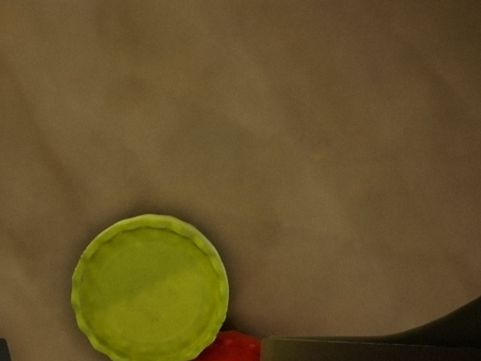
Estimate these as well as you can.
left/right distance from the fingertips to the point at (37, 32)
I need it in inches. 0.9 in left.
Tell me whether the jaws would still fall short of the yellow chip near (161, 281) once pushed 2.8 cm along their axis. nope
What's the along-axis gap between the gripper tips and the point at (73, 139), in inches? About 1.6 in along the axis.
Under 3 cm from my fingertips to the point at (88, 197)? nope
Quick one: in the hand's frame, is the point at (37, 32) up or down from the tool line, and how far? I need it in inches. It's 1.9 in up in the gripper's frame.
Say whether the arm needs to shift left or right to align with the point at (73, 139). Left for the point at (73, 139).
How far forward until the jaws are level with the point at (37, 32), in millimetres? 49 mm along the approach axis.
